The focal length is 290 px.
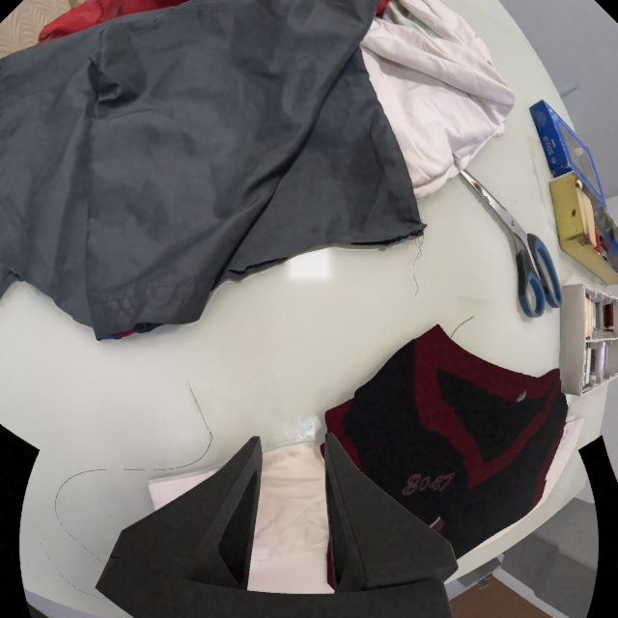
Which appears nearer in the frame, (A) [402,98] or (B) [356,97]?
(B) [356,97]

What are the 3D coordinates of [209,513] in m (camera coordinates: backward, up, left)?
(-0.057, -0.051, 0.025)

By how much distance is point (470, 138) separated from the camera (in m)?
0.20

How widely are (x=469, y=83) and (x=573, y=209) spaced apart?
229 mm

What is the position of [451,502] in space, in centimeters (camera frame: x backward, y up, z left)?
(-19.8, -17.4, -12.8)

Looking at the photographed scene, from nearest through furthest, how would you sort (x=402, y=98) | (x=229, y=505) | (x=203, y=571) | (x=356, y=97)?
(x=203, y=571)
(x=229, y=505)
(x=356, y=97)
(x=402, y=98)

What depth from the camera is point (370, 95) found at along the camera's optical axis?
17.0 centimetres

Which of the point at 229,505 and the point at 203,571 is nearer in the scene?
the point at 203,571

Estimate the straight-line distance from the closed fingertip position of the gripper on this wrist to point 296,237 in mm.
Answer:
124

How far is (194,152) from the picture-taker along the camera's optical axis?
0.16m

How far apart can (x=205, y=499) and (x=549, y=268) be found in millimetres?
373

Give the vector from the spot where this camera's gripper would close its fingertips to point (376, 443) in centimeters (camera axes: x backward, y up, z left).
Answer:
(-6.2, -3.2, -5.2)

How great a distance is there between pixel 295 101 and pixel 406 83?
0.392ft

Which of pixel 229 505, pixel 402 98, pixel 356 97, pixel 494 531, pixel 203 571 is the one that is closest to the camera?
pixel 203 571

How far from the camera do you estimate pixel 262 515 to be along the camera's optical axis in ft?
0.54

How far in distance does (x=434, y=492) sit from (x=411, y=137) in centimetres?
28.9

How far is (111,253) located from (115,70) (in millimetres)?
133

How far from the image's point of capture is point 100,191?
14.1cm

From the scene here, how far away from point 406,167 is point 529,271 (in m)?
0.18

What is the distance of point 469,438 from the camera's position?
0.664 ft

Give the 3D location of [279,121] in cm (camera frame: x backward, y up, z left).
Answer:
(-15.7, 11.9, 1.9)

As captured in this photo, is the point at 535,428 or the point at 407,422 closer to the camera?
the point at 407,422

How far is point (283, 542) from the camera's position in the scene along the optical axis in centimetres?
16.6

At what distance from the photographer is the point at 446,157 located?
0.21 m

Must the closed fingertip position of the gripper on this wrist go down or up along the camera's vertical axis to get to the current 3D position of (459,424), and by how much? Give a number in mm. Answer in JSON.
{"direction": "down", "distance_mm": 35}

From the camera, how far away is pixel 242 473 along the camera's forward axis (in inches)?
3.23

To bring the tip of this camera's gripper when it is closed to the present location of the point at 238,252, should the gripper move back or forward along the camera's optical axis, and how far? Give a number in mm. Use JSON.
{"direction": "forward", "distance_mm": 52}
